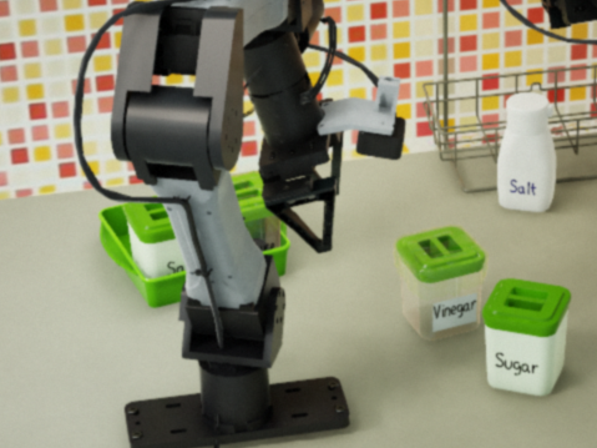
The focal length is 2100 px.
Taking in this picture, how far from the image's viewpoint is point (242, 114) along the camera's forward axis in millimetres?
1662

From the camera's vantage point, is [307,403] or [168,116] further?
[307,403]

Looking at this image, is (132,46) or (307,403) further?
(307,403)

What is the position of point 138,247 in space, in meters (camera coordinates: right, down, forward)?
(-0.159, 0.024, 2.082)

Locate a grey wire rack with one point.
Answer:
[445, 136]

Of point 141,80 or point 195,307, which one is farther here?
point 195,307

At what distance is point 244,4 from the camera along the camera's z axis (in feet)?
5.622

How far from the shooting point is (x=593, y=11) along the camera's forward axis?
2029 mm

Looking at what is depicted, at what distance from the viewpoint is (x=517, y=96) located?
7.196ft

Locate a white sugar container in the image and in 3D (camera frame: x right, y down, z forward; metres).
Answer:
(520,372), at (0.204, 0.136, 1.924)

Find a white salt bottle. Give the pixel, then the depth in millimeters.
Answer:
(532, 176), 2201 millimeters

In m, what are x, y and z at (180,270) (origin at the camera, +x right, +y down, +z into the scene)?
(-0.118, 0.046, 2.089)

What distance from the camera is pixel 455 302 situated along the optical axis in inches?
78.90

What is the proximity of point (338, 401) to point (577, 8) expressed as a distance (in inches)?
17.79

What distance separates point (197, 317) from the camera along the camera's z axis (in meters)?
1.839

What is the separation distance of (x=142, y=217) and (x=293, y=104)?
259 mm

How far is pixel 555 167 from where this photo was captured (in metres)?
2.219

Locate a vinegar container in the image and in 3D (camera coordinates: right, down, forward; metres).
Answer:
(433, 258), at (0.127, 0.033, 1.984)

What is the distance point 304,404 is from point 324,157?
0.225 meters

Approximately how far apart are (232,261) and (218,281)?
30 mm

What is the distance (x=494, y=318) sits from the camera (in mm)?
1901
